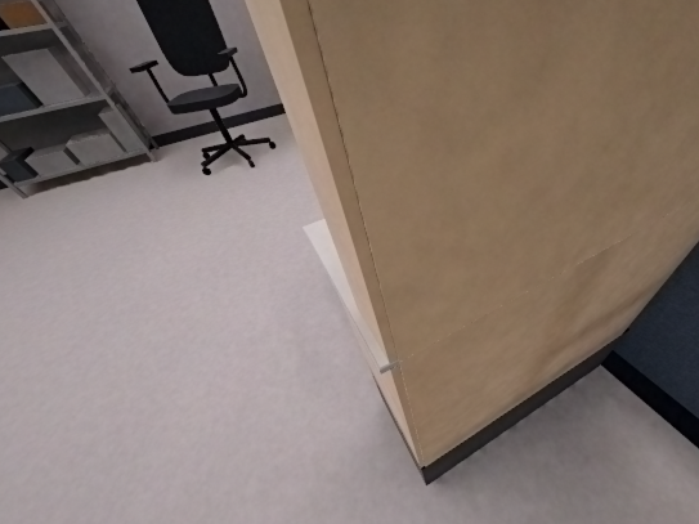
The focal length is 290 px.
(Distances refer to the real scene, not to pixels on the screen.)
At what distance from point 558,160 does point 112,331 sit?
1.796 metres

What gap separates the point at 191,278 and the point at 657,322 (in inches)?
76.07

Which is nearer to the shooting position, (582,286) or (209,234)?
(582,286)

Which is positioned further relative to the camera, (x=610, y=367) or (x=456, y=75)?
(x=610, y=367)

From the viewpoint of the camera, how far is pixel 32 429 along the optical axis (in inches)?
47.22

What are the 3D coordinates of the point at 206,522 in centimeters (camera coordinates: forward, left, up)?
(78.9, 36.2, -71.0)

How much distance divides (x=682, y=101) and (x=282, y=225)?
1.779m

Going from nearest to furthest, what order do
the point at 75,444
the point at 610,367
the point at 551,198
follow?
the point at 551,198, the point at 610,367, the point at 75,444

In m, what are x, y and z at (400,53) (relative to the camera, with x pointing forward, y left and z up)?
(0.121, -0.024, 0.081)

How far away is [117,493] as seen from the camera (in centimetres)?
92.6

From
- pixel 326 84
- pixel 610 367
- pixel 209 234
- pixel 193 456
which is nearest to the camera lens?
pixel 326 84

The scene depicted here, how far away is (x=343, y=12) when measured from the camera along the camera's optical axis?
0.111 m

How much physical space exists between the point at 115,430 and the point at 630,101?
149.7 centimetres

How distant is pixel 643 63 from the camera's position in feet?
0.524

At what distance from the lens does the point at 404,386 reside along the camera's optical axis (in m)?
0.295

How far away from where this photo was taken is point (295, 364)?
108.8cm

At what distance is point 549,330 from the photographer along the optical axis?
36.5 cm

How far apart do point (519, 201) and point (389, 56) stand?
0.133 meters

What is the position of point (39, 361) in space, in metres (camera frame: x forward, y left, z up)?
(1.472, 1.248, -0.448)

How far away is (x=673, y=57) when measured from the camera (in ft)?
0.540

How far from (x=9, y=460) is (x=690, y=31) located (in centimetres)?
181.0

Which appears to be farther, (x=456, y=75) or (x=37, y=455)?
(x=37, y=455)

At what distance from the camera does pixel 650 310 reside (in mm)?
628
